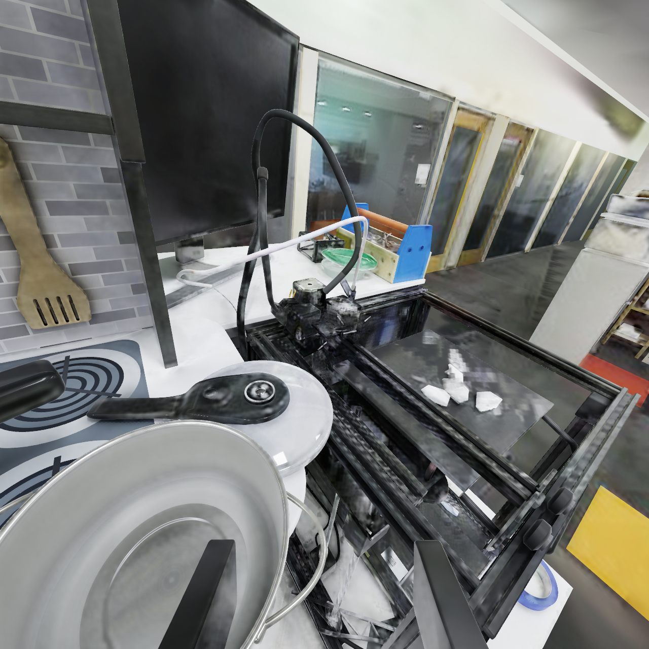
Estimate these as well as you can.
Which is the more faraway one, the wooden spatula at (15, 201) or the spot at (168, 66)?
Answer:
The spot at (168, 66)
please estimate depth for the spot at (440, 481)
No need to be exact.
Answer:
Approximately 36 cm
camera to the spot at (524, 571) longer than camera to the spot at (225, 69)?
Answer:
No
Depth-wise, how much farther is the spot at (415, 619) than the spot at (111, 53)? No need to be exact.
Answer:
Approximately 11 cm
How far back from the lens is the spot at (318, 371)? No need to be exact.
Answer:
Approximately 89 cm
